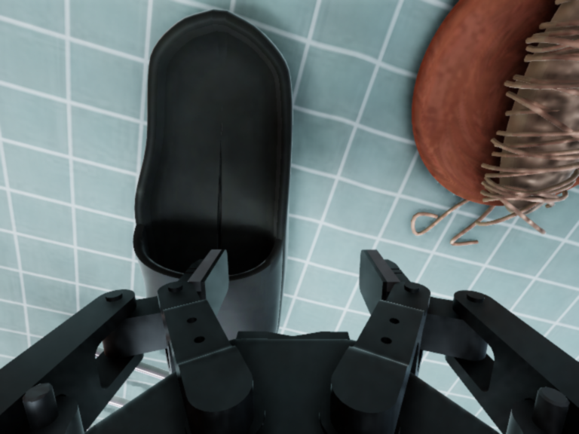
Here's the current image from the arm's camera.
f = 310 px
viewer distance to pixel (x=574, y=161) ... 184 mm
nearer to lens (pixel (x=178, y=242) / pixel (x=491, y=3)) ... Pixel (x=491, y=3)
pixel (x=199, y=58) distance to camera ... 169 mm
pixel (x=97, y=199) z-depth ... 234 mm
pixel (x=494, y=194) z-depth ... 199 mm
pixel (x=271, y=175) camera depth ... 194 mm
